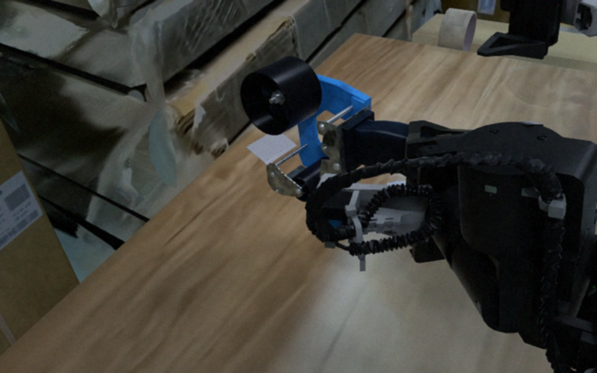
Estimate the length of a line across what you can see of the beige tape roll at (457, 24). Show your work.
Actual size ≈ 7.5 cm
Endpoints: (454, 48), (460, 9)
Size in pixels = √((460 - 454)² + (48 - 9)²) = 39 px
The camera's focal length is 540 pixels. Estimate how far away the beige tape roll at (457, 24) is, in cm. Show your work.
Depth = focal length · actual size / size in pixels = 540 · 7.5 / 39 = 103.8 cm
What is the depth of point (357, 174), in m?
0.29
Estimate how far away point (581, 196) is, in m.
0.27
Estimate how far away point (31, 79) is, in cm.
130.3
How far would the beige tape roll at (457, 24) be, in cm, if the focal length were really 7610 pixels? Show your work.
Depth = focal length · actual size / size in pixels = 7610 · 7.5 / 39 = 1463.5 cm
